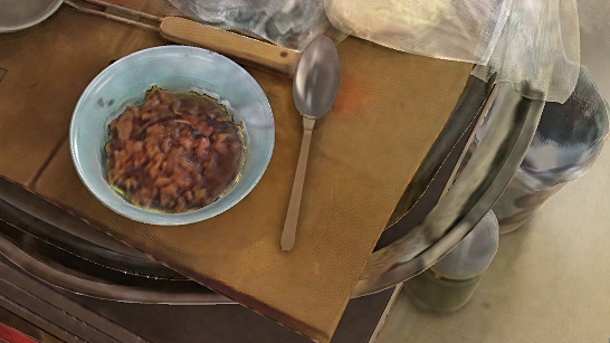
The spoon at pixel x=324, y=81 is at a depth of nine hundred fifty millimetres.
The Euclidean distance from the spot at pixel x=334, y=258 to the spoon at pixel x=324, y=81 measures one hundred seventy-seven millimetres.
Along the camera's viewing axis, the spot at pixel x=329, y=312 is eight hundred fifty-four millimetres out.
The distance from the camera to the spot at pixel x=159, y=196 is eight hundred sixty-two millimetres.
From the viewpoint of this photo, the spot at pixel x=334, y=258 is eight hundred seventy-five millimetres away.
